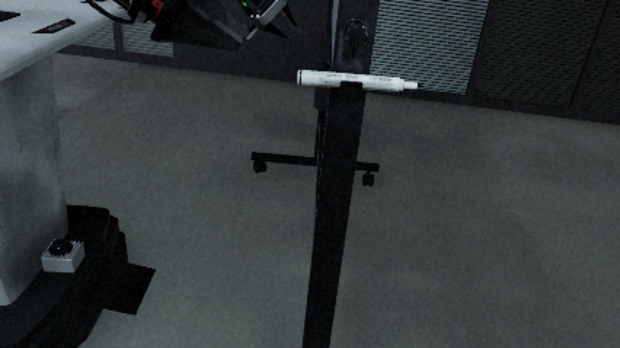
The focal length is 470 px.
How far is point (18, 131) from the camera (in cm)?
101.1
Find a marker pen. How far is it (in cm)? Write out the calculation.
Pixel: (395, 85)
Endpoints: (297, 77), (423, 85)
Size in the image = sqrt((423 - 297)^2 + (85 - 77)^2) = 126 px
Actual size ≈ 13.5 cm
Distance = focal length * actual size / size in the image = 470 * 13.5 / 126 = 50.4 cm
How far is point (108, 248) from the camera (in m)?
1.328
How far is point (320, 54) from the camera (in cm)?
122.5
